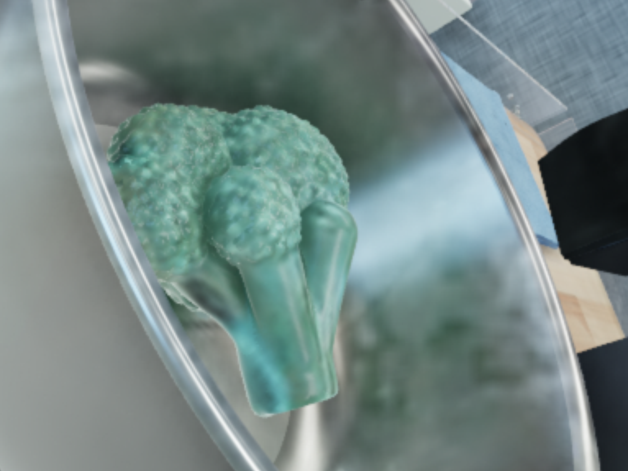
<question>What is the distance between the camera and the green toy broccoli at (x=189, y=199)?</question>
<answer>108 millimeters</answer>
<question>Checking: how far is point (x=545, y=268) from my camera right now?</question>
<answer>150 millimeters</answer>
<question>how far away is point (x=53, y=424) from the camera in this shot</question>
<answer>67 millimeters</answer>
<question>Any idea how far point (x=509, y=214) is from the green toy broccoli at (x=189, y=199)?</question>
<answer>73 millimeters</answer>
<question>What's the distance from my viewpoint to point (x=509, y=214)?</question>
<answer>153 millimeters</answer>
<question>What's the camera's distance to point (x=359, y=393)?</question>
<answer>153 millimeters</answer>
